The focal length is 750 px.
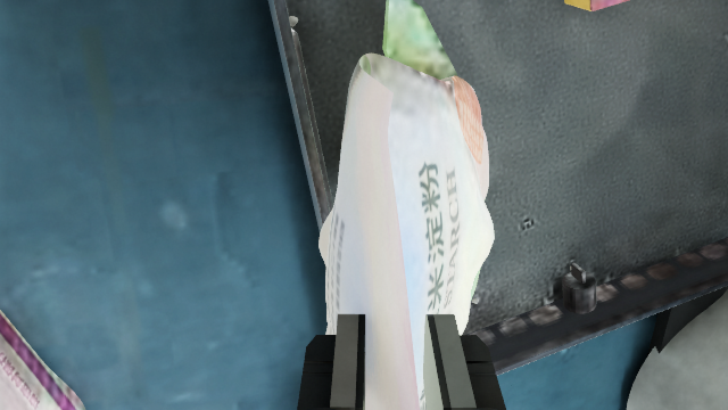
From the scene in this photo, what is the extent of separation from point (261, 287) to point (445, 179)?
0.17m

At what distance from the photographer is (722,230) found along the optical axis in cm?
44.6

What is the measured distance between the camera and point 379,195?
0.16 metres

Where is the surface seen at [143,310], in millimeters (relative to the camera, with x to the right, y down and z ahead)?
(-102, 49, 346)

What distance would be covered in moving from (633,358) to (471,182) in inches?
11.49

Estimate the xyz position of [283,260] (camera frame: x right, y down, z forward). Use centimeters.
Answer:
(-3.9, 2.7, 36.0)

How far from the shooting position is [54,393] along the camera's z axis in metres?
0.34

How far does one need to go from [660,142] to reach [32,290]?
0.32 m

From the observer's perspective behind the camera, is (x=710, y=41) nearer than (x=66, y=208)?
No

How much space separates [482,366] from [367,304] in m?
0.03

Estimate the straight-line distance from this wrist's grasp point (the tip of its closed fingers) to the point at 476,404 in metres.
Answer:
0.03

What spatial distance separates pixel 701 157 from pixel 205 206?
0.27 meters

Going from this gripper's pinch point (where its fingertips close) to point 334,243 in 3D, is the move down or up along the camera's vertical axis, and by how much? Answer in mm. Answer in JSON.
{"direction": "up", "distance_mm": 27}

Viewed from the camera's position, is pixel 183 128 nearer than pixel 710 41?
Yes

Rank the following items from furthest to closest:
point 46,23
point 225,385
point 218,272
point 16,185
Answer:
1. point 225,385
2. point 218,272
3. point 16,185
4. point 46,23

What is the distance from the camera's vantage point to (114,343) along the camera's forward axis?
34.8 centimetres

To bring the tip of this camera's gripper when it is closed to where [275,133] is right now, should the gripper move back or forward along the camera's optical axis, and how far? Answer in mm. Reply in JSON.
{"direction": "forward", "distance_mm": 154}

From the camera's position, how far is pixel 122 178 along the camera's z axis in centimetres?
31.7

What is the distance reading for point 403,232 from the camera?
201 mm

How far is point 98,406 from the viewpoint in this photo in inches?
14.11

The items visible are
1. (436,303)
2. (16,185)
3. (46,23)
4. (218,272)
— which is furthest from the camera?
(218,272)

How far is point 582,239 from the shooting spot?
41.3 cm

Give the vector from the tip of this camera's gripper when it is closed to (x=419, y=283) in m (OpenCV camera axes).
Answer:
(0.008, -0.016, 0.030)

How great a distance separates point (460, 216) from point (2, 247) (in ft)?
0.65

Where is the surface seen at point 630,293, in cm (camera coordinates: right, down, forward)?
(15.0, 5.0, 42.1)

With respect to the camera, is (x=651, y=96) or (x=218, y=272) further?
(x=651, y=96)

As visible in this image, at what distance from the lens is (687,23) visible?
0.38 m
